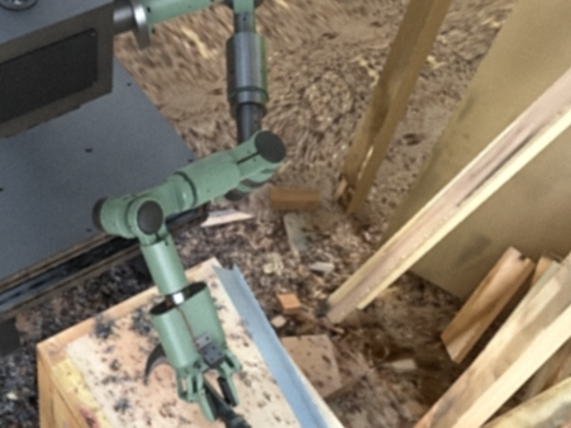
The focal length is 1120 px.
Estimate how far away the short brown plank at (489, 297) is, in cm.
236.0
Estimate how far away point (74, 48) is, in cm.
188.4
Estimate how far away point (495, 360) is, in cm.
183.5
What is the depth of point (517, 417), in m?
2.079
